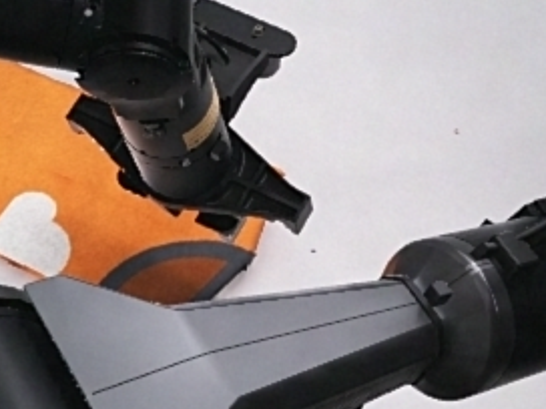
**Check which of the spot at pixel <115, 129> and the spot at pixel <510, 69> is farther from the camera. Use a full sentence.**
Of the pair the spot at pixel <115, 129> and the spot at pixel <510, 69>, the one farther out is the spot at pixel <510, 69>.

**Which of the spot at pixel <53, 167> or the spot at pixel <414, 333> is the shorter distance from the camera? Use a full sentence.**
In this photo, of the spot at pixel <53, 167> and the spot at pixel <414, 333>, the one closer to the camera is the spot at pixel <414, 333>.

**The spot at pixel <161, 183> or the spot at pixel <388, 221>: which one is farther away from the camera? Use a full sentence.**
In terms of distance to the camera, between the spot at pixel <161, 183> and the spot at pixel <388, 221> the larger belongs to the spot at pixel <388, 221>.

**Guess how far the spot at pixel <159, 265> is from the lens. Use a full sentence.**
The distance between the lens and the spot at pixel <159, 265> is 34.6 inches.

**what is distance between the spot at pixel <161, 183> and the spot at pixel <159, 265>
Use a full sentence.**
From the spot at pixel <161, 183> to the spot at pixel <159, 265> it is 5.9 inches.

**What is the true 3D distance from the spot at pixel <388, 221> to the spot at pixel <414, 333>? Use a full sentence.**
Measured point to point, the spot at pixel <388, 221> and the spot at pixel <414, 333> are 21.0 inches apart.

